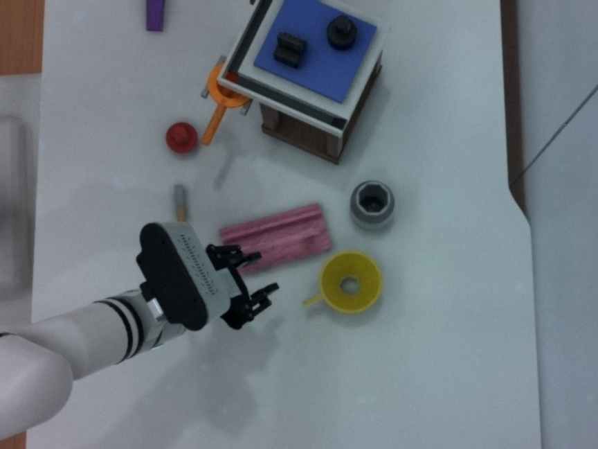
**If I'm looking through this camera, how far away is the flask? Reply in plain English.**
Estimated at 104.7 centimetres.

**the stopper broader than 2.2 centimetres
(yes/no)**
Yes.

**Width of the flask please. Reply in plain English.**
Something like 5.2 centimetres.

